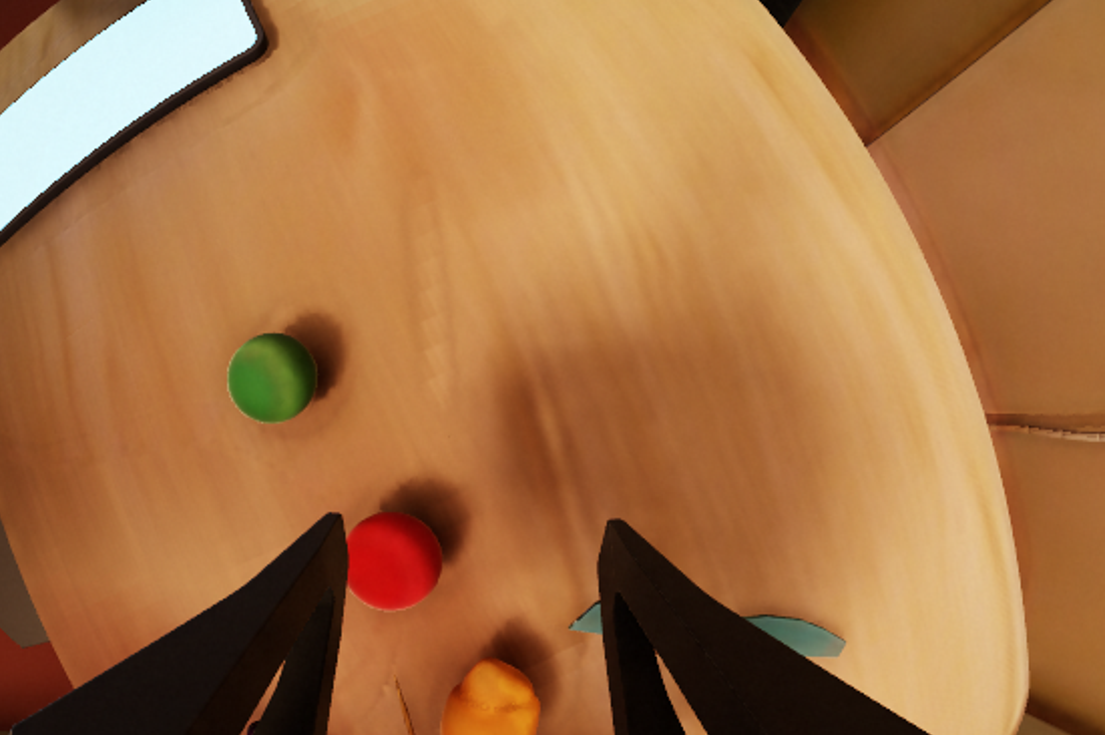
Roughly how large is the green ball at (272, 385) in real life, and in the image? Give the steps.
Real span: about 2.6 cm
Edges: (272, 333), (272, 423)
Span in pixels = 423 - 333 = 90 px
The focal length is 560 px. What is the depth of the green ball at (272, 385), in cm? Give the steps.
Distance from the camera = focal length * real span / span in pixels = 560 * 2.6 / 90 = 16.2 cm
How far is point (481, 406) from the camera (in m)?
0.177
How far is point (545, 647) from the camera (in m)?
0.171
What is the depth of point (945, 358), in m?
0.173
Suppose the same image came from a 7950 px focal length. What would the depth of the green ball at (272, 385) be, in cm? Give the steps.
Distance from the camera = focal length * real span / span in pixels = 7950 * 2.6 / 90 = 229.7 cm
